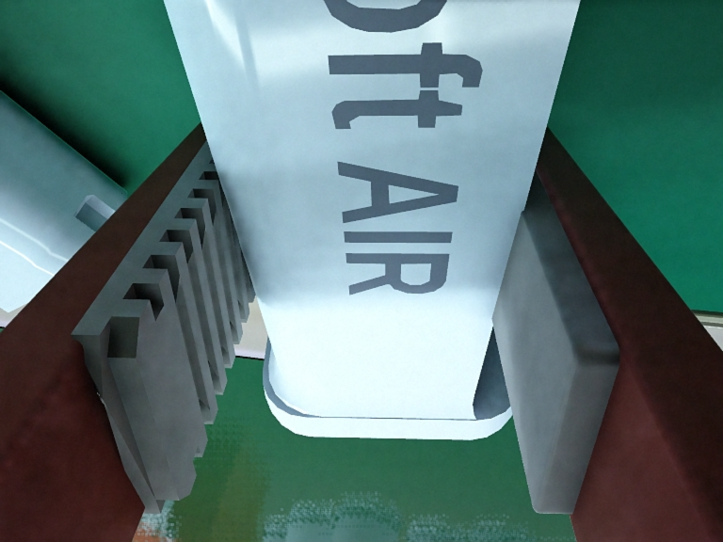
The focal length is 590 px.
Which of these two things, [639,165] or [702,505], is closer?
[702,505]

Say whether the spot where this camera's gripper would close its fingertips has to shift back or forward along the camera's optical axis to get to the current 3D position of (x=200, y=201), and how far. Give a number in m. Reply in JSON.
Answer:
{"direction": "back", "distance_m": 0.023}

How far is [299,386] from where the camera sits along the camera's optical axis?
3.47 inches

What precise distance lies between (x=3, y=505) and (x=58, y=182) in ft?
0.313

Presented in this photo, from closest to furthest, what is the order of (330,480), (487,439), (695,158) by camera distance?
(695,158) < (487,439) < (330,480)

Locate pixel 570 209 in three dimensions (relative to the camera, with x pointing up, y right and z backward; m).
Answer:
(0.006, 0.019, -0.054)

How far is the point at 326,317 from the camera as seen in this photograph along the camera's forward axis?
0.233ft

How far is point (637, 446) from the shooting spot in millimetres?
36

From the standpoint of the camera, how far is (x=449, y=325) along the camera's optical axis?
7.2 cm

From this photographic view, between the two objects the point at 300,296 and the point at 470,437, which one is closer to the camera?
the point at 300,296

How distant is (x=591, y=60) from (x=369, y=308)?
0.174 ft

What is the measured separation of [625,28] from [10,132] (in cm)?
10.6

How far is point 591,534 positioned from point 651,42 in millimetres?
71

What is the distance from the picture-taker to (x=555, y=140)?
67 mm

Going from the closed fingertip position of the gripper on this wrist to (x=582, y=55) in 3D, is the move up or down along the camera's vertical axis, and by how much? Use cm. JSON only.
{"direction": "up", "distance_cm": 2.2}

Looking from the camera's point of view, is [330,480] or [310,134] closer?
[310,134]

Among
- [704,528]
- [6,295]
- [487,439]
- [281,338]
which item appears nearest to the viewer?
[704,528]

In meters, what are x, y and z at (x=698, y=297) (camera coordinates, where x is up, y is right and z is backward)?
(-0.006, 0.071, -0.124)

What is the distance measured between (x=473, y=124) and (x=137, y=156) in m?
0.095

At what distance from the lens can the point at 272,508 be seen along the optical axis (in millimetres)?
306

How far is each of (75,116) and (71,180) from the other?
0.013m

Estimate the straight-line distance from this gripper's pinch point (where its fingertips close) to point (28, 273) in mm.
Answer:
76

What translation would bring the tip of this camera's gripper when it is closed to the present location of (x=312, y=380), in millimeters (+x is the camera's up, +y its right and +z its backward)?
(-26, -8, -7)

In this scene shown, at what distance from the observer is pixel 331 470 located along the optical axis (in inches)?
9.73

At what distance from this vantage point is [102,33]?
101 millimetres

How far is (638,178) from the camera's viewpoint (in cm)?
10.4

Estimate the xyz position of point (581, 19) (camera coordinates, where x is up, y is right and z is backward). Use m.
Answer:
(0.036, 0.031, -0.084)
